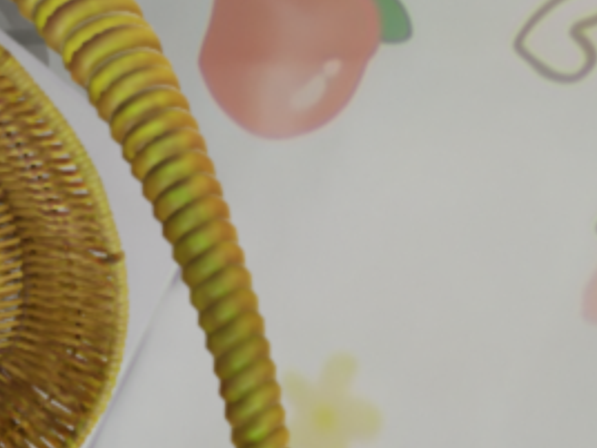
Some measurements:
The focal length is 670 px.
**distance camera the point at (257, 319)
[centimetres]**
9.0 centimetres

**What's the spatial distance between the point at (110, 377) and the point at (139, 304)? [centimetres]**
17.2 centimetres

**Say which is nearer to the lens: the point at (152, 141) or the point at (101, 302).**
the point at (152, 141)

**I want to know how far the point at (152, 141) is from the point at (257, 319). [centimetres]**
2.8 centimetres

**Camera-to-point at (110, 377) range? [centimetres]**
30.8 centimetres

